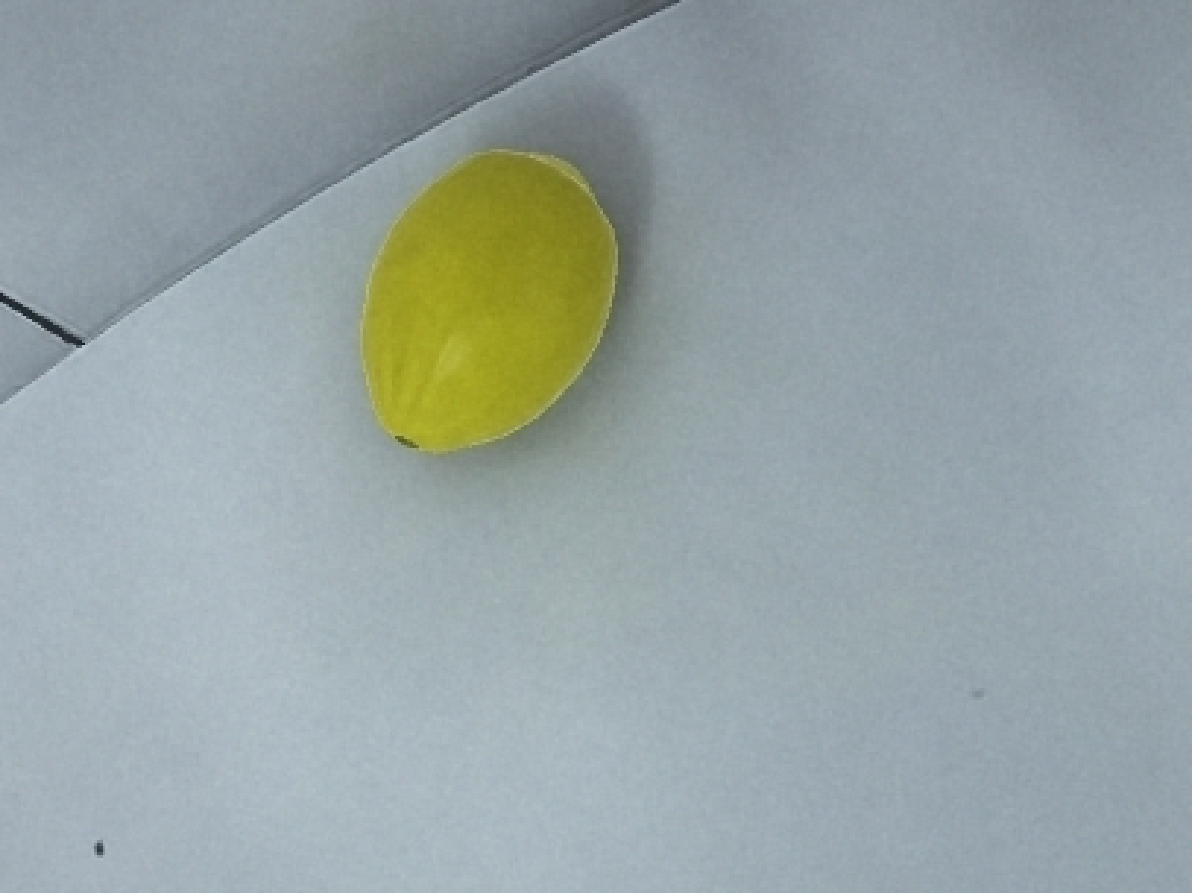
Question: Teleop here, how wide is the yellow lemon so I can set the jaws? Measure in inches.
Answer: 2.5in

